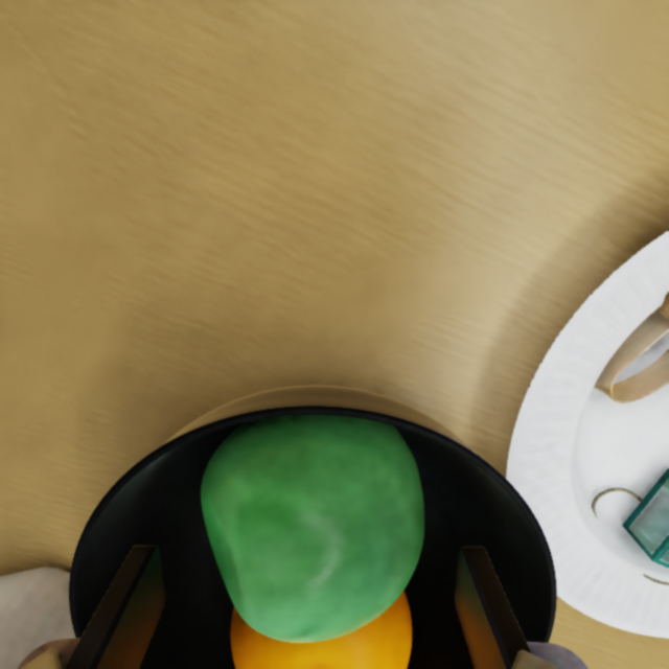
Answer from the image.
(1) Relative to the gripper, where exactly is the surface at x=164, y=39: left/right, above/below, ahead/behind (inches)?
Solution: The move is 2.1 inches left, 6.2 inches up and 2.8 inches forward.
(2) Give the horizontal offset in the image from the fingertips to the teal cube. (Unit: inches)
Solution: From here, 6.1 inches right.
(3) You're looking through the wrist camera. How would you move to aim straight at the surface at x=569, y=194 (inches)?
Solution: 4.0 inches right and 4.1 inches up in the gripper's own frame.
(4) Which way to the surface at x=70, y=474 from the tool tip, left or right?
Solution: Left!
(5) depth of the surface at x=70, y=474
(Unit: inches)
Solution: 8.8 inches from the camera.
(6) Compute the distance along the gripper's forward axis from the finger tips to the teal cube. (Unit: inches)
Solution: Still 2.5 inches.
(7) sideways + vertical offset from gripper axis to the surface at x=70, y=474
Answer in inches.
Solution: The in-plane displacement from the gripper axis to the surface at x=70, y=474 amounts to 4.7 inches left and 1.0 inches down.
